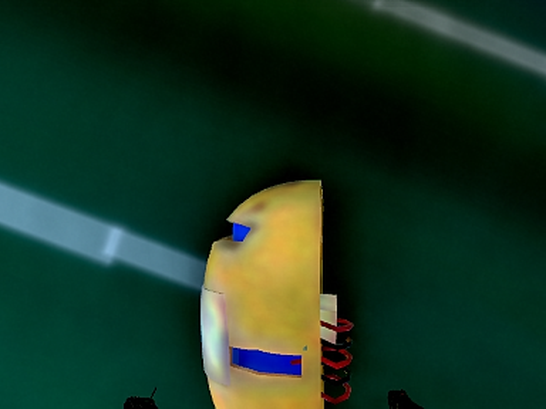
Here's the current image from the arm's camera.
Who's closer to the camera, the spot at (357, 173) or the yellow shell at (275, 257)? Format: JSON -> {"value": "yellow shell at (275, 257)"}
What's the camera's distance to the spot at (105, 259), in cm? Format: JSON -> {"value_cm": 12.4}
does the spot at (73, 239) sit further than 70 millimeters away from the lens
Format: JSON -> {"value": true}
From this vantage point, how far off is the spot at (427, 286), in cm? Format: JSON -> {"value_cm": 12.3}
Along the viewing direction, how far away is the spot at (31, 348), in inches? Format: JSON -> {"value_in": 4.9}
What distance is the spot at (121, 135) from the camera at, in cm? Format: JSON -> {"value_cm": 12.1}
